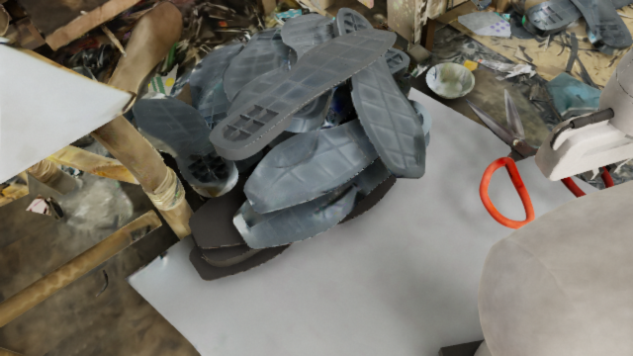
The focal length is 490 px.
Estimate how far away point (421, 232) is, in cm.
65.9
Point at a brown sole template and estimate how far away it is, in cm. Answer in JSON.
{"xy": [159, 21], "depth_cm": 97.1}
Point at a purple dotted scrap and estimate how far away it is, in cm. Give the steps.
Pixel: (483, 19)
Edges: (458, 21), (509, 25)
Apparent size = sqrt((509 - 458)^2 + (25 - 21)^2) = 51 px
True size: about 9.7 cm
Depth = focal length * true size / apparent size = 490 * 9.7 / 51 = 93.2 cm
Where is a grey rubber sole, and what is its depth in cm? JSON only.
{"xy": [236, 142], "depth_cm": 47.4}
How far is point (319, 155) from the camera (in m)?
0.584
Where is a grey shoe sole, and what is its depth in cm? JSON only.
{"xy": [280, 182], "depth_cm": 57.1}
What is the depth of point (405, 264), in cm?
63.5
